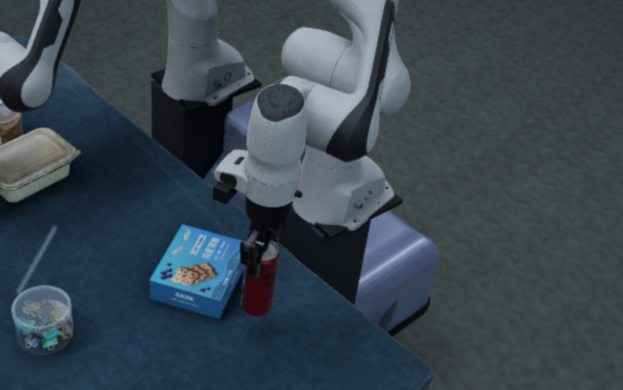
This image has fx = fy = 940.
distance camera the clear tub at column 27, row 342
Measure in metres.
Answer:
1.59m.
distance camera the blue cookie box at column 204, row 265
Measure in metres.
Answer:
1.74m.
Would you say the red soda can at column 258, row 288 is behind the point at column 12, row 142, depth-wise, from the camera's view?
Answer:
No.
